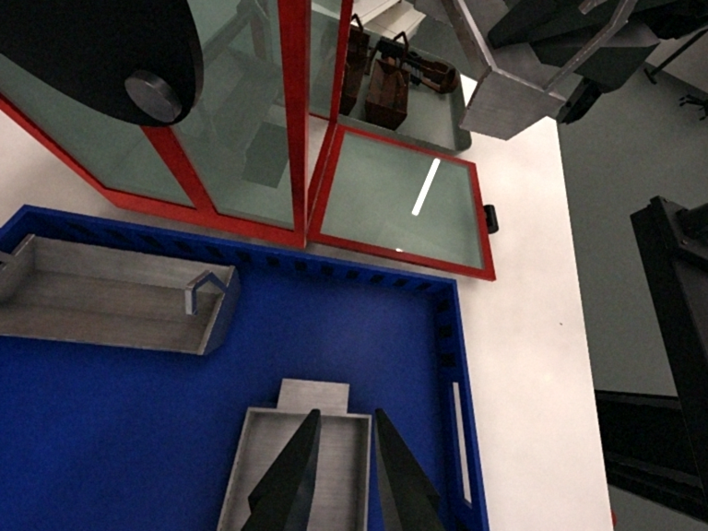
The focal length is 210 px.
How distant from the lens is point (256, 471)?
11.8cm

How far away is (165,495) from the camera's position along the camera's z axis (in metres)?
0.109

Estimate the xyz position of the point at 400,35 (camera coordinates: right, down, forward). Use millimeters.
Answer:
(61, -302, 279)

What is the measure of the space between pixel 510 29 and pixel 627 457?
29.90 inches

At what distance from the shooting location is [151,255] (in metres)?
0.132

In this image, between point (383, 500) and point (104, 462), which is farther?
point (104, 462)

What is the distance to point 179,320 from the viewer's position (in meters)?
0.130

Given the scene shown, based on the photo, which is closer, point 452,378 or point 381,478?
point 381,478

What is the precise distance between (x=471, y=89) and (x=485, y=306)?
1.387 ft

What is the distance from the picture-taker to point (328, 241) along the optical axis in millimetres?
174

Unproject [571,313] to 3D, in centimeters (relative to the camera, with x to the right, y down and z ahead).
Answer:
(22.7, 5.1, 22.2)

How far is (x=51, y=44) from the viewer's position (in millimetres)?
69

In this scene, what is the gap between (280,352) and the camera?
0.482 ft

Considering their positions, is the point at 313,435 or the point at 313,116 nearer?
the point at 313,435

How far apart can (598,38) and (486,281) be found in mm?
174

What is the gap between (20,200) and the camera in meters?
0.157
